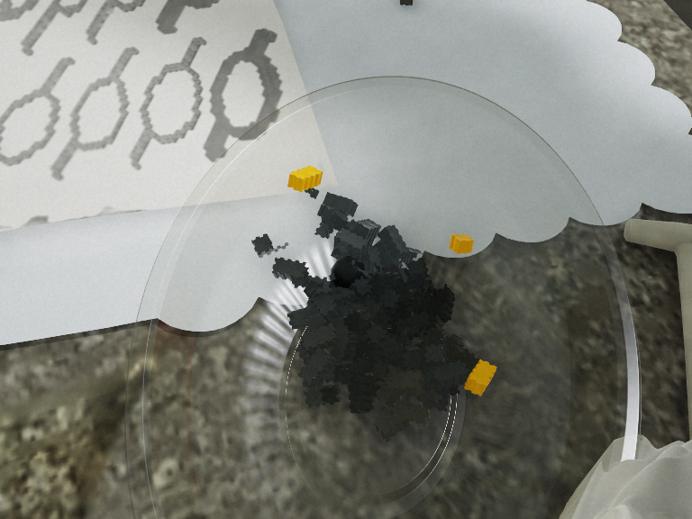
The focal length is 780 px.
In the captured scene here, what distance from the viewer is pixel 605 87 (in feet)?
1.39

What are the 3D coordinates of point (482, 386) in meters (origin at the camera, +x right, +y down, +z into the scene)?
(0.052, 0.049, 0.298)

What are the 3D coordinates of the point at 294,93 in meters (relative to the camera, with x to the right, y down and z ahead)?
(-0.027, -0.087, 0.406)

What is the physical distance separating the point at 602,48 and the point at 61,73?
0.979 feet

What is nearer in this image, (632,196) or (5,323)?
(5,323)

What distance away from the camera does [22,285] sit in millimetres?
334

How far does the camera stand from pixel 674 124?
0.41m

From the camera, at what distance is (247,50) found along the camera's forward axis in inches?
16.72

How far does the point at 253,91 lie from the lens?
0.41m

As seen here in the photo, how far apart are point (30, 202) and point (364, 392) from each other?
6.80 inches

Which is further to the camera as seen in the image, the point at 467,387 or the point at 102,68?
the point at 102,68

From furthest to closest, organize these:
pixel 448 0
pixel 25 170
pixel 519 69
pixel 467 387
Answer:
pixel 448 0, pixel 519 69, pixel 25 170, pixel 467 387

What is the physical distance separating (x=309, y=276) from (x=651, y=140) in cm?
20.0

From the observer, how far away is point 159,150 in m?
0.37

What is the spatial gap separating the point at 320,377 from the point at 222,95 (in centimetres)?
17.1

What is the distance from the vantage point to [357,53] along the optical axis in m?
0.43

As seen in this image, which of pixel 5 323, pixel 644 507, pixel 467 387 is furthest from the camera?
pixel 5 323

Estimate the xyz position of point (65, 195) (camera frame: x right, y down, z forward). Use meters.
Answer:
(-0.127, -0.029, 0.351)

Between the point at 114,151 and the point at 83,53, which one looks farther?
the point at 83,53

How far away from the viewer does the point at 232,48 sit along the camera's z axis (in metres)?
0.43

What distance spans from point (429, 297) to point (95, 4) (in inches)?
10.51

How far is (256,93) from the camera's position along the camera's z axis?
0.41 meters

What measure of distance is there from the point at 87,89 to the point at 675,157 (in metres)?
0.30
